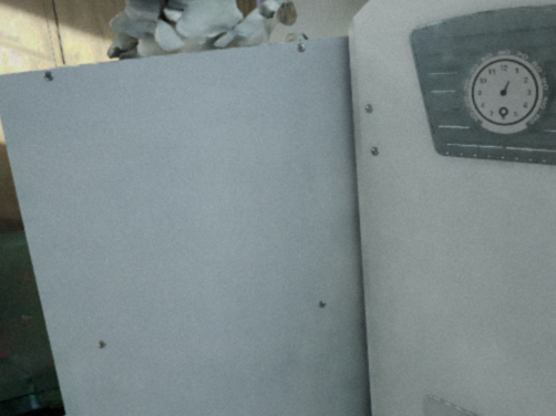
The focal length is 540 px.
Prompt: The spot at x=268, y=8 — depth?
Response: 60 cm, roughly.

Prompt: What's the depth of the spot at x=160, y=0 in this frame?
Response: It's 49 cm away.

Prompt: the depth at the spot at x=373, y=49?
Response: About 41 cm.

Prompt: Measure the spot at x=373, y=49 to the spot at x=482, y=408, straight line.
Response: Straight line: 29 cm.

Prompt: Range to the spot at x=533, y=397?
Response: Roughly 40 cm.

